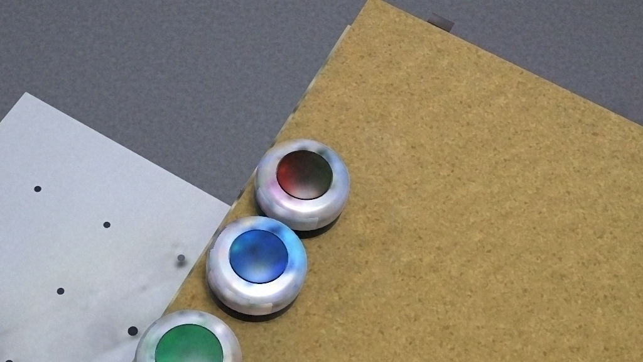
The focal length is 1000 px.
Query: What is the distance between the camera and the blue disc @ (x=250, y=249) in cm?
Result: That's 70.4 cm.
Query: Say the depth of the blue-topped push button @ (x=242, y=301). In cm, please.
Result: Around 69.2 cm.
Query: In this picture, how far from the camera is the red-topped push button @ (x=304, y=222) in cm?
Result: The red-topped push button @ (x=304, y=222) sits about 73.3 cm away.
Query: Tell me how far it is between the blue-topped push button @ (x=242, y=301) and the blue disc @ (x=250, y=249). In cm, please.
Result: approx 3.8 cm
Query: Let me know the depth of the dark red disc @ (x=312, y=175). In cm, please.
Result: Looks like 74.2 cm.
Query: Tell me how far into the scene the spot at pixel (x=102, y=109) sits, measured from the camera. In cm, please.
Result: I'd estimate 222.4 cm.
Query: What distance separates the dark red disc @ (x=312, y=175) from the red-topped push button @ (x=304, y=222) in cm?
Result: My estimate is 3.6 cm.
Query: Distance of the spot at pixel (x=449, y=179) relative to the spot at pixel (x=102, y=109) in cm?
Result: Straight line: 154.2 cm.
